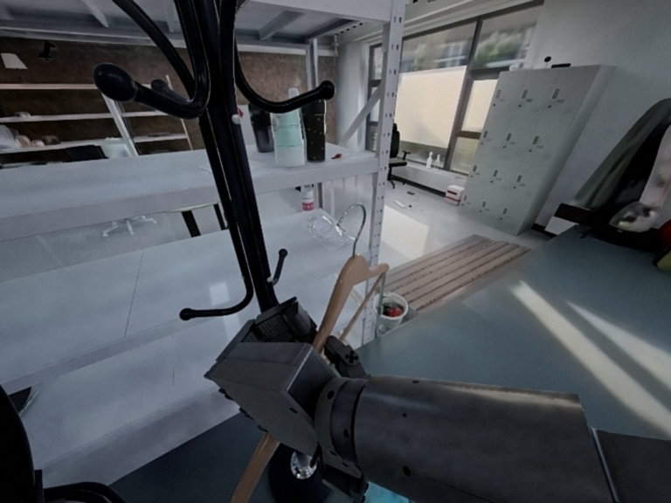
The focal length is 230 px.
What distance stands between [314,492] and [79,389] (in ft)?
3.591

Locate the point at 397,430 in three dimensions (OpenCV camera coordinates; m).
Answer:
(0.027, 0.080, 0.103)

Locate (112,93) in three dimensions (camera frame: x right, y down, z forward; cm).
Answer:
(-14.7, -10.4, 15.3)

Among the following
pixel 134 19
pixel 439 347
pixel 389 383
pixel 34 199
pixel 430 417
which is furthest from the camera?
pixel 439 347

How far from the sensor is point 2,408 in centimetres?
44.1

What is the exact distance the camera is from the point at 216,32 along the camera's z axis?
9.27 inches

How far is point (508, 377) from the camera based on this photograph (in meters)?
1.353

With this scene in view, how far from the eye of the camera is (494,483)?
0.077m

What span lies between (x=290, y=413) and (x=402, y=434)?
2.86 inches

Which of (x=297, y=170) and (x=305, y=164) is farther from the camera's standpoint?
(x=305, y=164)

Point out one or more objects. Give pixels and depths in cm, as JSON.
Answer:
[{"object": "light brown clothes hanger", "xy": [354, 264], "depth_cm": 28.6}, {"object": "pale green white bottle", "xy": [286, 145], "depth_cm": 73.9}, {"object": "white cord coil", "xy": [328, 230], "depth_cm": 123.2}]

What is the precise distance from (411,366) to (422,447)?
152.6 cm

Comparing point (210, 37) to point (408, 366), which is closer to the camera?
point (210, 37)

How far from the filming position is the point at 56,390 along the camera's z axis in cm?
99.8

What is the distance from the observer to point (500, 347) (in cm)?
151.7

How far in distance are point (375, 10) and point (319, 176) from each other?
46.7 centimetres

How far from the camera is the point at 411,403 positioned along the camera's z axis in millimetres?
107

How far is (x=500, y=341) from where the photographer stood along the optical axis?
1549mm
